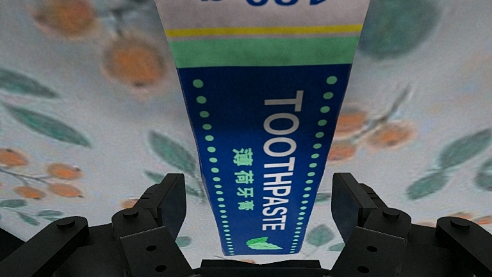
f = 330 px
Relative to the gripper's fingertips, the surface at <273, 205> is positioned 0.3 in to the right, 0.4 in down and 0.2 in forward.
Reaching the surface at <220, 226> means the fingers travel 0.8 in to the left, 1.1 in down and 0.8 in forward.
Ignoring sideways offset, the surface at <274, 226> is ahead of the fingertips along the gripper's axis by 0.9 in.
Lining my fingers up with the surface at <274, 226> takes a sideways move of 0.4 in to the right.
